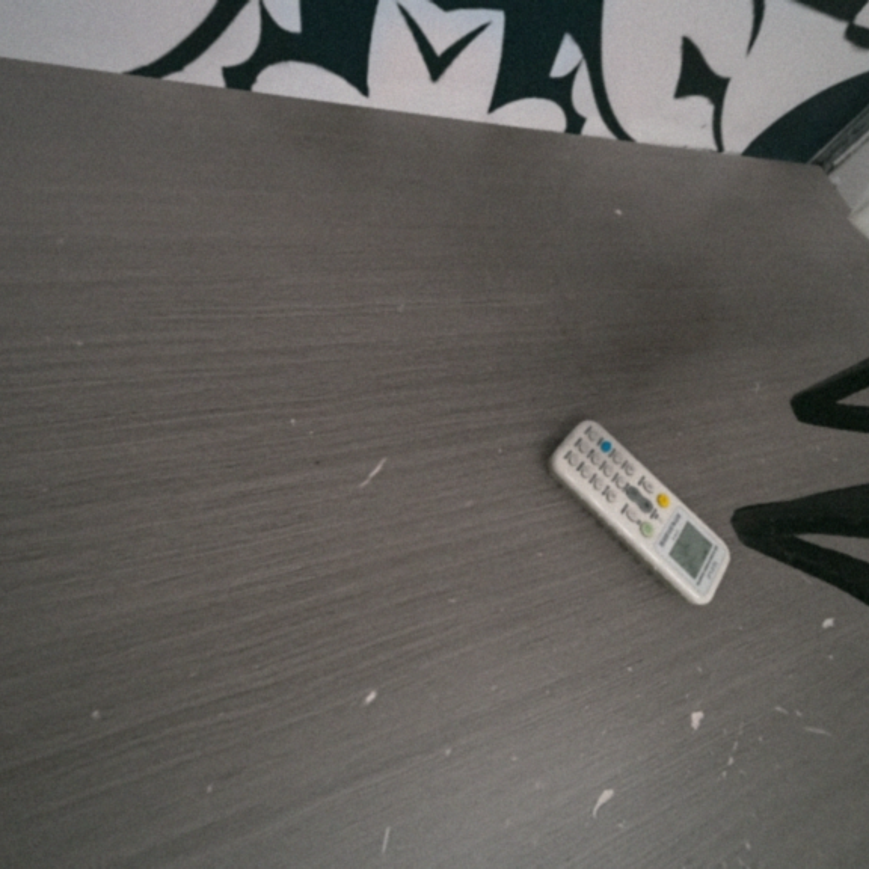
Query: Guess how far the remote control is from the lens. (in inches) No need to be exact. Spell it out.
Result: eleven inches
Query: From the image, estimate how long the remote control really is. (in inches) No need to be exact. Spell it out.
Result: five inches
